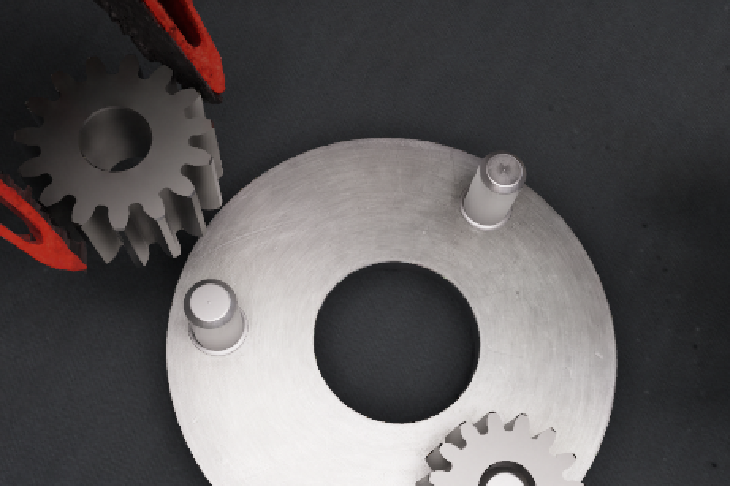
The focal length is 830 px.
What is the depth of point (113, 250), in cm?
19.6
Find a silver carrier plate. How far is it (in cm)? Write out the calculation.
Location: (266, 445)
Edge pixels: (209, 481), (565, 223)
Span in pixels = √((565 − 209)² + (481 − 223)²) = 440 px
Physical span ≈ 13.6 cm
Distance = focal length × physical span ÷ span in pixels = 830 × 13.6 ÷ 440 = 25.7 cm
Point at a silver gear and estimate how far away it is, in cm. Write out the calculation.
Location: (173, 184)
Edge pixels: (50, 76), (202, 235)
Span in pixels = √((202 − 50)² + (235 − 76)²) = 220 px
Physical span ≈ 4.8 cm
Distance = focal length × physical span ÷ span in pixels = 830 × 4.8 ÷ 220 = 18.1 cm
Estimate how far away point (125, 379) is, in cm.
24.8
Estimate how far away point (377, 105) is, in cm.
28.4
